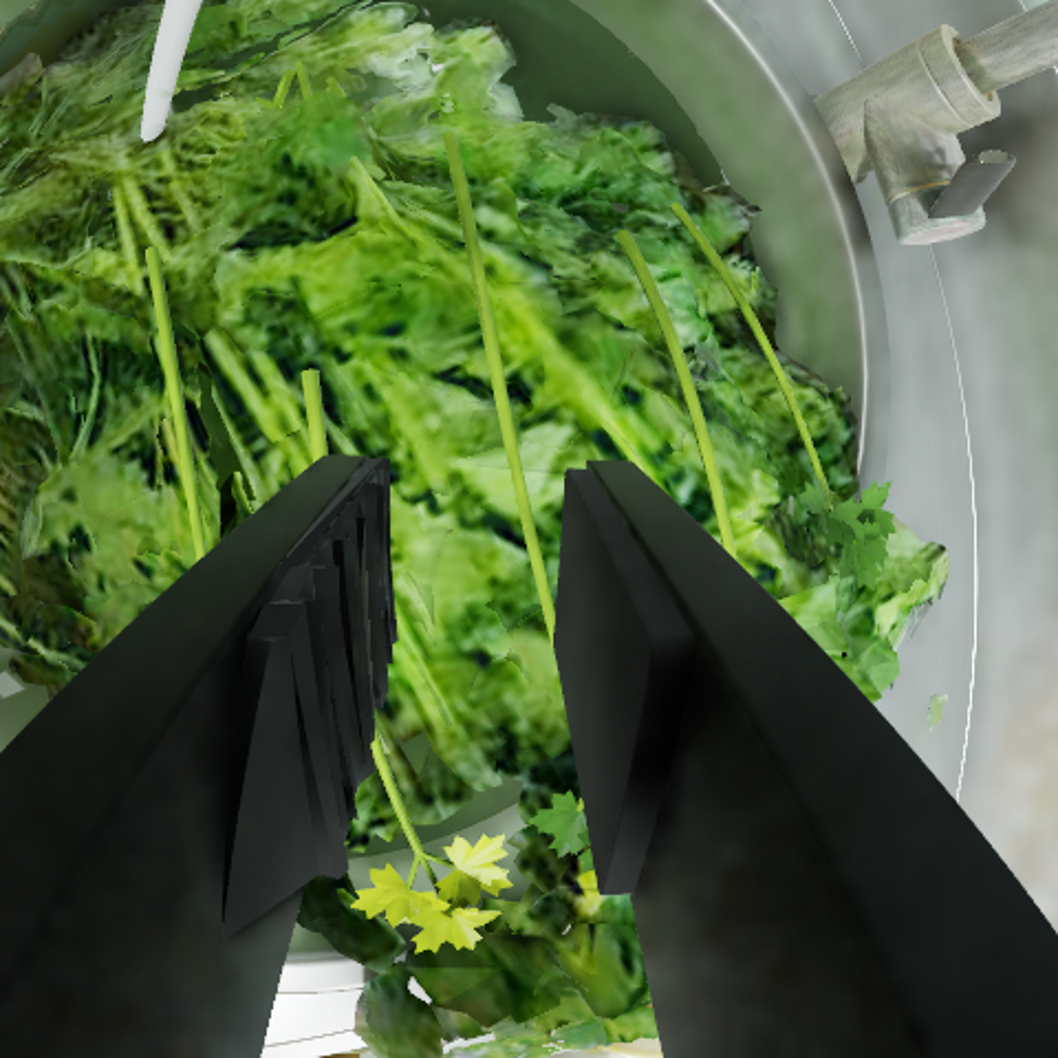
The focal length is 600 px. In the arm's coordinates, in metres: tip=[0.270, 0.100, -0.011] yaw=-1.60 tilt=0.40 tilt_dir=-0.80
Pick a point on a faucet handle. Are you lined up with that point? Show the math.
Faucet handle: pixel (988, 173)
Where the gripper would land: (395, 524)
Offset right in the image ≈ 0.163 m
Offset up in the image ≈ 0.117 m
Image right, in the arm's axes = (cos(yaw), sin(yaw)) = (cos(-1.60), sin(-1.60)) = (-0.029, -1.000)
Image up, in the arm's axes = (-sin(yaw), cos(yaw)) = (1.000, -0.029)
Move = offset right · image right + offset up · image up = 0.163 · (-0.029, -1.000) + 0.117 · (1.000, -0.029) = (0.112, -0.166) m
Target = tip + move = (0.270, 0.100) + (0.112, -0.166) = (0.382, -0.066) m
Length of the move = √(0.112² + (-0.166)²) = 0.200 m
Lined up (within 0.02 m)? 0.200 ≥ 0.02, so no
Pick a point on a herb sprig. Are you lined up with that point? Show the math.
Herb sprig: pixel (501, 391)
Where the gripper would land: (395, 524)
Offset right in the image ≈ 0.022 m
Offset up in the image ≈ 0.034 m
Image right, in the arm's axes = (cos(yaw), sin(yaw)) = (cos(-1.60), sin(-1.60)) = (-0.029, -1.000)
Image up, in the arm's axes = (-sin(yaw), cos(yaw)) = (1.000, -0.029)
Move = offset right · image right + offset up · image up = 0.022 · (-0.029, -1.000) + 0.034 · (1.000, -0.029) = (0.033, -0.023) m
Target = tip + move = (0.270, 0.100) + (0.033, -0.023) = (0.303, 0.077) m
Length of the move = √(0.033² + (-0.023)²) = 0.040 m
Lined up (within 0.02 m)? 0.040 ≥ 0.02, so no
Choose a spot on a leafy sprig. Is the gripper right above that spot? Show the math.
Leafy sprig: pixel (474, 873)
Where the gripper would land: (395, 524)
Offset right in the image ≈ 0.014 m
Offset up in the image ≈ -0.087 m
Image right, in the arm's axes = (cos(yaw), sin(yaw)) = (cos(-1.60), sin(-1.60)) = (-0.029, -1.000)
Image up, in the arm's axes = (-sin(yaw), cos(yaw)) = (1.000, -0.029)
Move = offset right · image right + offset up · image up = 0.014 · (-0.029, -1.000) + (-0.087) · (1.000, -0.029) = (-0.087, -0.011) m
Target = tip + move = (0.270, 0.100) + (-0.087, -0.011) = (0.183, 0.089) m
Length of the move = √((-0.087)² + (-0.011)²) = 0.088 m
Lined up (within 0.02 m)? 0.088 ≥ 0.02, so no
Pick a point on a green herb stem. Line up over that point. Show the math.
Green herb stem: pixel (153, 258)
Where the gripper would land: (395, 524)
Offset right in the image ≈ -0.076 m
Offset up in the image ≈ 0.080 m
Image right, in the arm's axes = (cos(yaw), sin(yaw)) = (cos(-1.60), sin(-1.60)) = (-0.029, -1.000)
Image up, in the arm's axes = (-sin(yaw), cos(yaw)) = (1.000, -0.029)
Move = offset right · image right + offset up · image up = -0.076 · (-0.029, -1.000) + 0.080 · (1.000, -0.029) = (0.082, 0.074) m
Target = tip + move = (0.270, 0.100) + (0.082, 0.074) = (0.352, 0.174) m
Length of the move = √(0.082² + 0.074²) = 0.110 m
Lined up already (within 0.02 m)? 0.110 ≥ 0.02, so no
